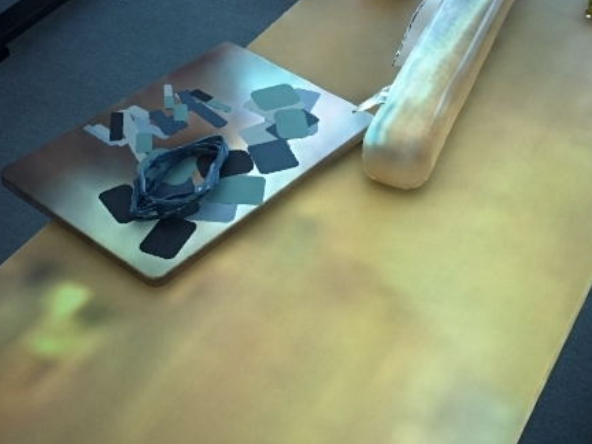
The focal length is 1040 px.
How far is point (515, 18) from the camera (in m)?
1.27
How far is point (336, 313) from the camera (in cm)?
88.4
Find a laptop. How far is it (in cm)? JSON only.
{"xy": [276, 148], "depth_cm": 102.5}
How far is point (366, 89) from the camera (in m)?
1.14
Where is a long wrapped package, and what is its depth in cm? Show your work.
Location: (466, 13)
Edge pixels: (404, 38), (476, 74)
Span in pixels = √((476 - 404)² + (74 - 38)²) = 80 px
Actual span ≈ 9.1 cm
Distance from the camera = focal length × actual span / span in pixels = 1040 × 9.1 / 80 = 118.3 cm
